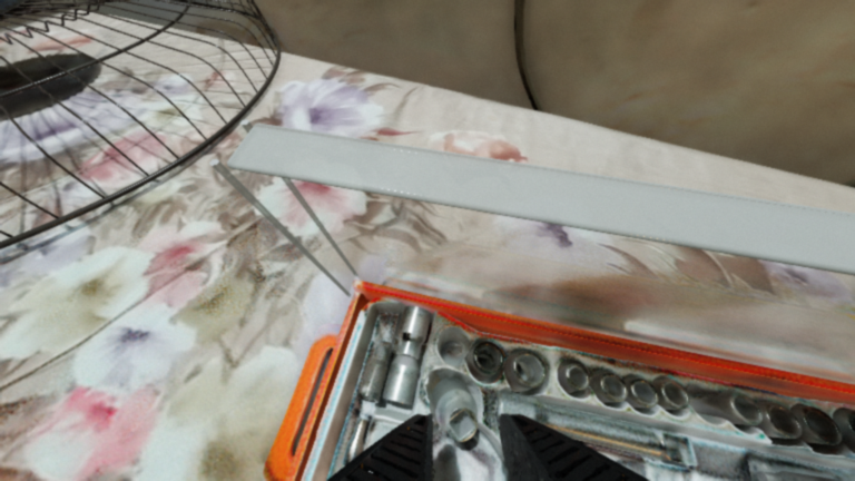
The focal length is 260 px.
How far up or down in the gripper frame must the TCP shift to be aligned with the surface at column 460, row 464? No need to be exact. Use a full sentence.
In the eye-in-hand camera, the up/down gap between the gripper's aim and the surface at column 460, row 464 is 4cm down.
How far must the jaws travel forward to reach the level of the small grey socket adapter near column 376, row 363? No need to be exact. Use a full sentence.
Only counting the approach direction, the small grey socket adapter near column 376, row 363 is forward of the fingertip plane by 4cm.
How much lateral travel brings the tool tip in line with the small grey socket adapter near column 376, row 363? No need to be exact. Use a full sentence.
The side-to-side move that centers the gripper on the small grey socket adapter near column 376, row 363 is 3cm left.
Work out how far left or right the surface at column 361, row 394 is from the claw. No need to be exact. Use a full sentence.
The arm's lateral step to align the jaws with the surface at column 361, row 394 is 4cm left.
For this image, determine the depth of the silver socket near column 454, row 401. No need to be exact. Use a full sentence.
The camera depth at the silver socket near column 454, row 401 is 10cm.
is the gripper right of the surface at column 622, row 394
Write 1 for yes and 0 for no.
0
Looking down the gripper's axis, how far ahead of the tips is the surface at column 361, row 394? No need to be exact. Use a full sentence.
The approach-axis offset between the TCP and the surface at column 361, row 394 is 3cm.
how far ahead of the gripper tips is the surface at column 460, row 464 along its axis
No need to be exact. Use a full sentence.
Moving straight along its axis, the tool tip reaches the level of the surface at column 460, row 464 after 3cm.
